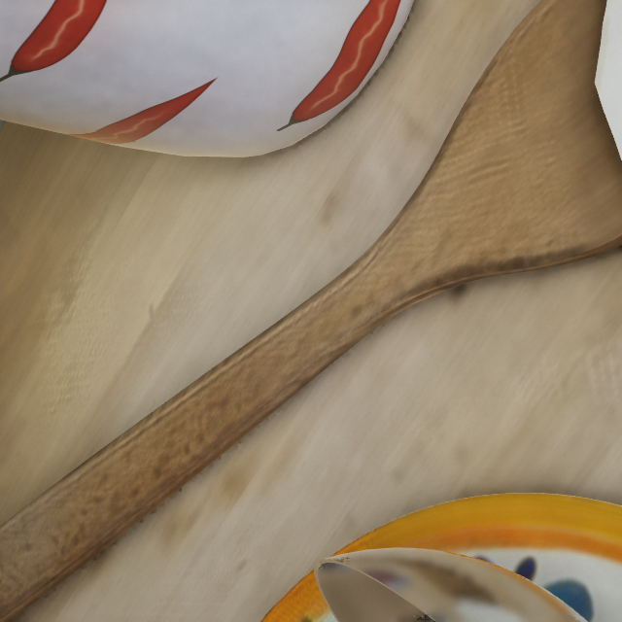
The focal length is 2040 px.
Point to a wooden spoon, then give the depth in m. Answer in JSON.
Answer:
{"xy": [520, 191], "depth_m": 0.489}

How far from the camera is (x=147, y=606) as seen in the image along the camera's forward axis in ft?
1.919

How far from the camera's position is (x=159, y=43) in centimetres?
48.9

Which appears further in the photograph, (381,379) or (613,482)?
(381,379)

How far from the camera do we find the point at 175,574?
57.8 centimetres

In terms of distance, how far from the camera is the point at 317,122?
1.786 ft

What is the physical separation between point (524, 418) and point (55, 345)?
19.3cm

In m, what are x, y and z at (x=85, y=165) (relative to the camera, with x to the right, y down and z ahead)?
(-0.070, -0.045, 0.630)

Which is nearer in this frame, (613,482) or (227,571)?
(613,482)

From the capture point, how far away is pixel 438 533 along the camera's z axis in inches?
19.00

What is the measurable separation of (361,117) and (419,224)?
0.154ft

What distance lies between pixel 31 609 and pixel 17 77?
0.204m

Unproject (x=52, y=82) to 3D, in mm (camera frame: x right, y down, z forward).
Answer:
(-62, -55, 490)

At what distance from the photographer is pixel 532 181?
48.7 cm

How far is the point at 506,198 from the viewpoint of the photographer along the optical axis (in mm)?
491

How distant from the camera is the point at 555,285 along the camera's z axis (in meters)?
0.488

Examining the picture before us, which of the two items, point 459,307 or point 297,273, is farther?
point 297,273

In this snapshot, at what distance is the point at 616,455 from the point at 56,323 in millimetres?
223
